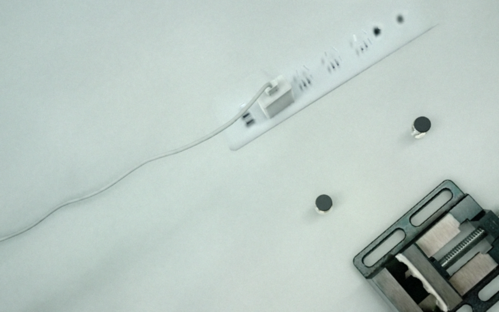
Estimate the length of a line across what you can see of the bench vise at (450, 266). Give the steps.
Actual span ~ 13.6 cm
Opposite edges: (405, 213), (487, 310)
Apparent span = sqrt((487 - 405)**2 + (310 - 213)**2) = 127 px
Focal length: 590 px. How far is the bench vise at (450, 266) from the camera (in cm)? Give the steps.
Depth = focal length * actual span / apparent span = 590 * 13.6 / 127 = 63.2 cm
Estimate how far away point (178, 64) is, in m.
0.770
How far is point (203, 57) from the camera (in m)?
0.767
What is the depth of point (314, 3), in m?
0.763
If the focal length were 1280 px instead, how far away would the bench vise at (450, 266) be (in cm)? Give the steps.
Depth = focal length * actual span / apparent span = 1280 * 13.6 / 127 = 137.1 cm
